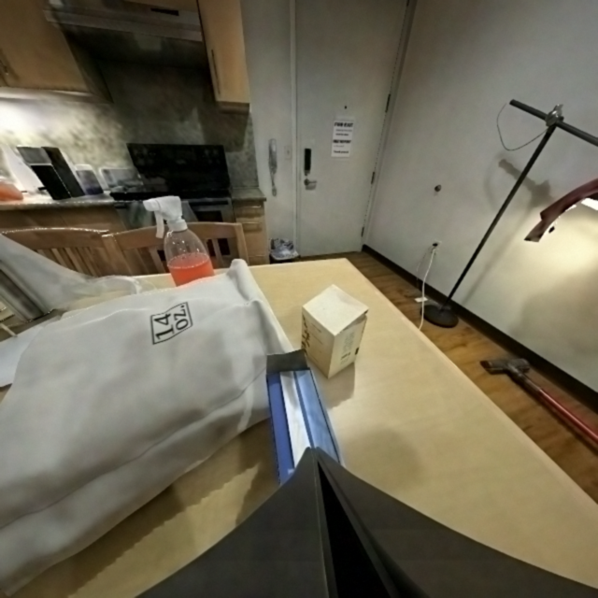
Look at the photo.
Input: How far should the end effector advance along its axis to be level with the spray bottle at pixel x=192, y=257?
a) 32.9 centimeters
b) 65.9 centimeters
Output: a) 32.9 centimeters
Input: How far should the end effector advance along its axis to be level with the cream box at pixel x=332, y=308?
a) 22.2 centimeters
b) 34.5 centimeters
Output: a) 22.2 centimeters
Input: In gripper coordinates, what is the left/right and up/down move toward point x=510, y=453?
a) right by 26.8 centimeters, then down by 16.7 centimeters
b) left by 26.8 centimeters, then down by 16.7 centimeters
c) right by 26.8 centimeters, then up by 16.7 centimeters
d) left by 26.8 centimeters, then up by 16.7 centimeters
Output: a) right by 26.8 centimeters, then down by 16.7 centimeters
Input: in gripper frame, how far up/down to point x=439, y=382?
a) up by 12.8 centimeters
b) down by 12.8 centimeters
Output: b) down by 12.8 centimeters
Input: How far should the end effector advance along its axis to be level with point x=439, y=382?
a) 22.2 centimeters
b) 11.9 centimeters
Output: a) 22.2 centimeters
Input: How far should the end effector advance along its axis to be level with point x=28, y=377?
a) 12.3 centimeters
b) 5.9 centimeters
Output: a) 12.3 centimeters
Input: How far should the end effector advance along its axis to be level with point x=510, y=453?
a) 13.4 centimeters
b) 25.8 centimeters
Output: a) 13.4 centimeters
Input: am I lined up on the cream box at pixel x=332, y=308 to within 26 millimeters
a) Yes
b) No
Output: b) No
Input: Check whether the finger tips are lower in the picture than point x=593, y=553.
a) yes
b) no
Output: b) no
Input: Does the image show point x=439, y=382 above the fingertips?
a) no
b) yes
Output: b) yes
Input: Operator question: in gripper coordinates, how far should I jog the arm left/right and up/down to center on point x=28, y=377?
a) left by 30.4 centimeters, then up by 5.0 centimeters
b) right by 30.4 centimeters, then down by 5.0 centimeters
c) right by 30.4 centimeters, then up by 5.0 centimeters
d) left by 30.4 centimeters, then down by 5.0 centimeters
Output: d) left by 30.4 centimeters, then down by 5.0 centimeters
